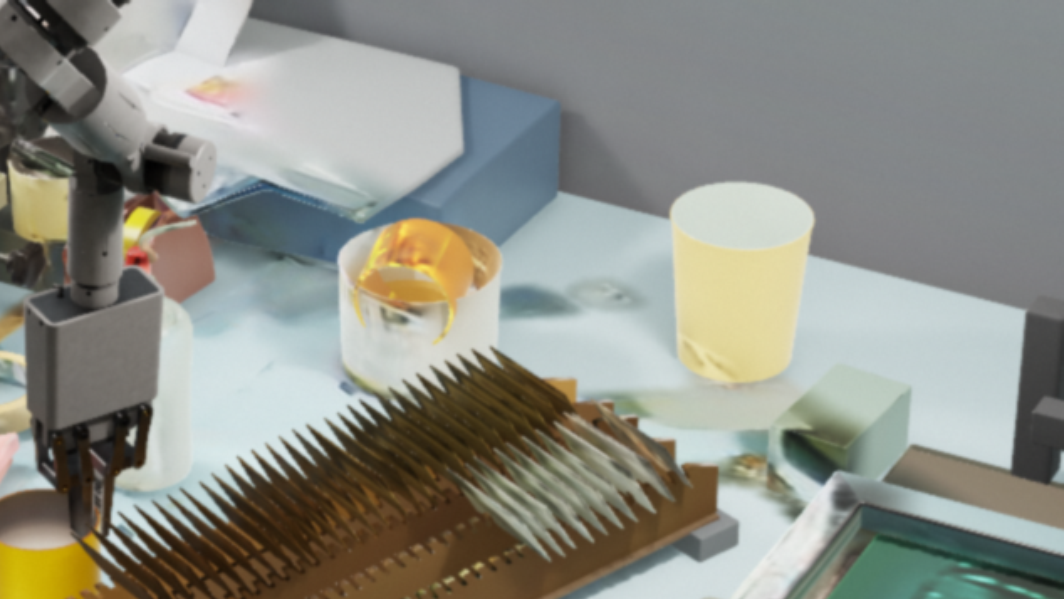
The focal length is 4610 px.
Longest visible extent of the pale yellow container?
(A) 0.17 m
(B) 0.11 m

A

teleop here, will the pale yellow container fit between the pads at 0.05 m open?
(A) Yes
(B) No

B

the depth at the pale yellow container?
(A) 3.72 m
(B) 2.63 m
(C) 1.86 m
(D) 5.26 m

A

